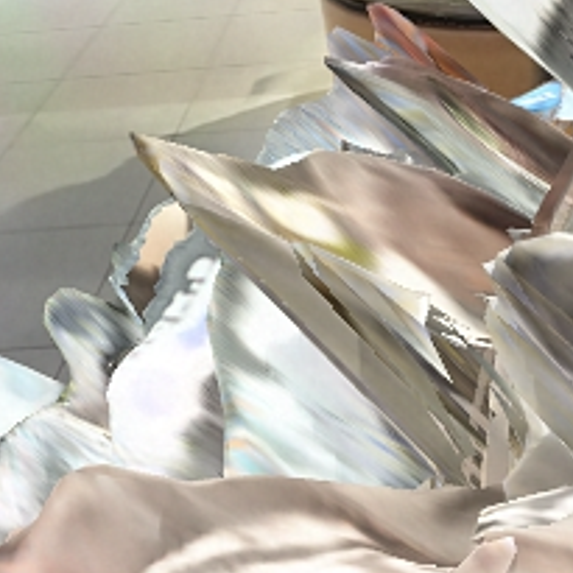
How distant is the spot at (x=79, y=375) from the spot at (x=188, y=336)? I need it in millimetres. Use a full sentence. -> distance from the spot at (x=188, y=336) to the spot at (x=79, y=375) is roughly 42 mm
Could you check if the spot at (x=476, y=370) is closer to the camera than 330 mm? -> Yes
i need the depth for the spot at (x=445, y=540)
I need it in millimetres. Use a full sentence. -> Measured from the camera, the spot at (x=445, y=540) is 87 mm away.
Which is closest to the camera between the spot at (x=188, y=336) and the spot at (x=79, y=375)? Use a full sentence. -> Weighing the spot at (x=188, y=336) against the spot at (x=79, y=375) for camera distance, the nearer is the spot at (x=188, y=336).
